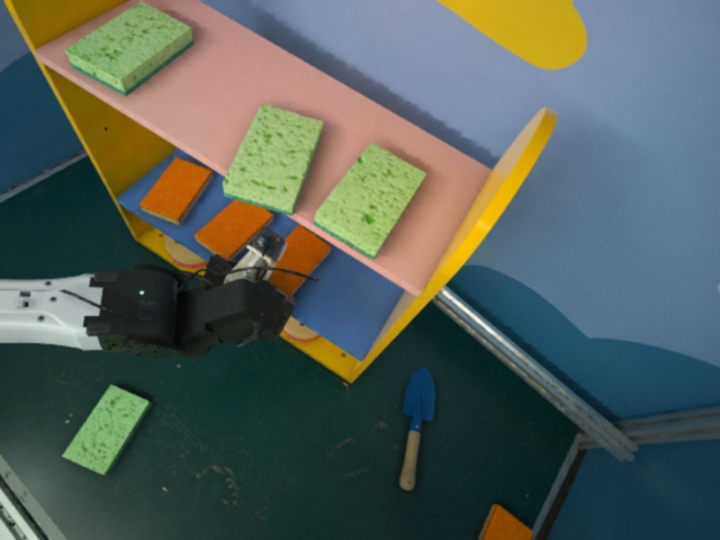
Checking the blue toy shovel located at (x=420, y=401) against the green cleaning sponge located at (x=120, y=404), the one with less depth is the green cleaning sponge.
The picture puts the surface at (x=300, y=36) at a depth of 647 mm.
For the orange cleaning sponge located at (x=185, y=182) versus the surface at (x=371, y=12), the deeper object is the orange cleaning sponge located at (x=185, y=182).
The picture puts the surface at (x=197, y=259) at a depth of 728 mm.
In this image, the depth of the surface at (x=269, y=480) is roughly 637 mm.
From the viewpoint of this photo, the surface at (x=44, y=222) is 750 mm away.
